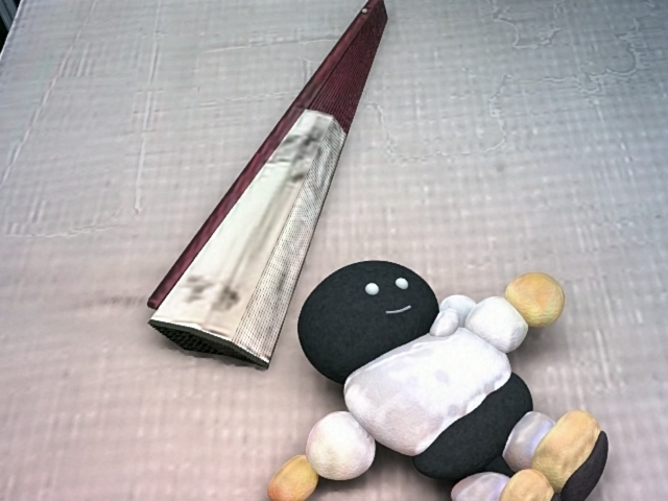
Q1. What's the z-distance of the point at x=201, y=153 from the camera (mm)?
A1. 647

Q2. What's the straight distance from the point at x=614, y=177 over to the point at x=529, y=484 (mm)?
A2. 244

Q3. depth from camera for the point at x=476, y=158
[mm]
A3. 618

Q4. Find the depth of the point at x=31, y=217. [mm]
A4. 625

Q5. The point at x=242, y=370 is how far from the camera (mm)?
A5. 533

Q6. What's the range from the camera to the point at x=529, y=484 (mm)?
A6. 433

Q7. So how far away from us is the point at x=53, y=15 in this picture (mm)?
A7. 766

